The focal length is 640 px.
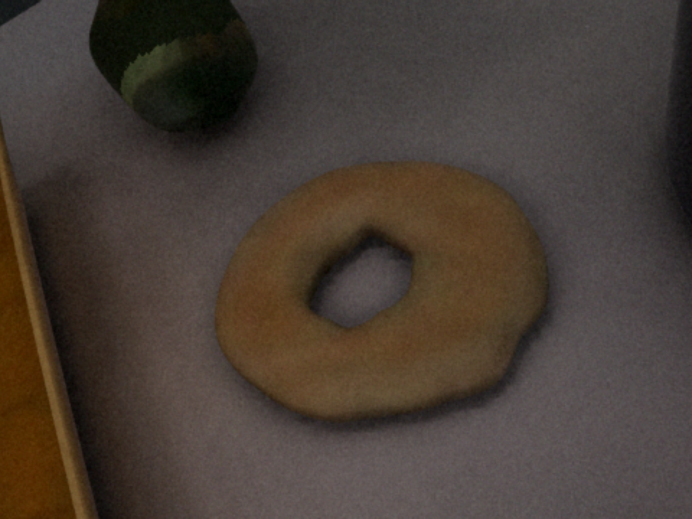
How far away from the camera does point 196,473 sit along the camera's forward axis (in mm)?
207

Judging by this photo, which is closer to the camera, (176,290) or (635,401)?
(635,401)

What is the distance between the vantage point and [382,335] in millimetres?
199

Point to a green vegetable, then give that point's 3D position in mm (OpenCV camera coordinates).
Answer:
[165, 62], at (-69, -75, 241)

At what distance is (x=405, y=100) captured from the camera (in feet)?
0.873

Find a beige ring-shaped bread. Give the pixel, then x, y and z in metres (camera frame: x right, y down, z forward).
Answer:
(264, 339), at (-0.027, 0.026, 0.207)

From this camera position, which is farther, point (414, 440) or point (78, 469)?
point (414, 440)

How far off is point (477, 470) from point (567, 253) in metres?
0.078

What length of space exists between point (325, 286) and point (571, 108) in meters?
0.114

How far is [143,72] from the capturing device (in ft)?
0.803

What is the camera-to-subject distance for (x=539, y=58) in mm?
260

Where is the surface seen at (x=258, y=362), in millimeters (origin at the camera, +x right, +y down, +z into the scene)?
(-28, 33, 205)

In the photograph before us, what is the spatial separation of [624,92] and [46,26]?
1.003 feet

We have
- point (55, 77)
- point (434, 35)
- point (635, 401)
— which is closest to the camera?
point (635, 401)

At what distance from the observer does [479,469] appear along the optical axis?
0.189 meters

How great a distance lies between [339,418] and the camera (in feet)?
0.643

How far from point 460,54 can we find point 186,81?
0.376 ft

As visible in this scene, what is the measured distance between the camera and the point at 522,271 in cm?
20.0

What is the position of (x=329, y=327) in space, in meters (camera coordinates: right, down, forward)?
(-0.005, 0.022, 0.206)
